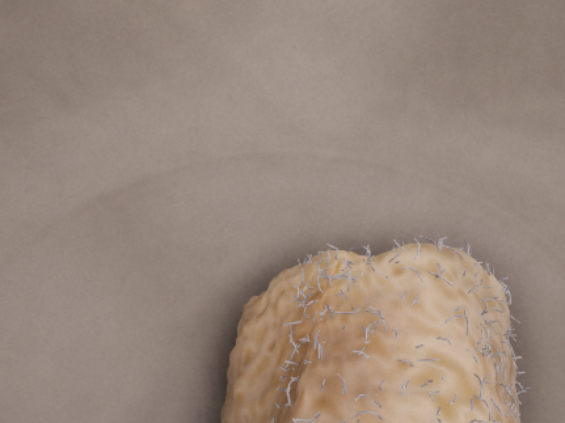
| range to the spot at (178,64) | 16.0cm |
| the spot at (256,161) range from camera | 16.1cm |
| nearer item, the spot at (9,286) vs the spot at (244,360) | The spot at (244,360) |
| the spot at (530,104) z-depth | 15.1cm |
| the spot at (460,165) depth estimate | 15.6cm |
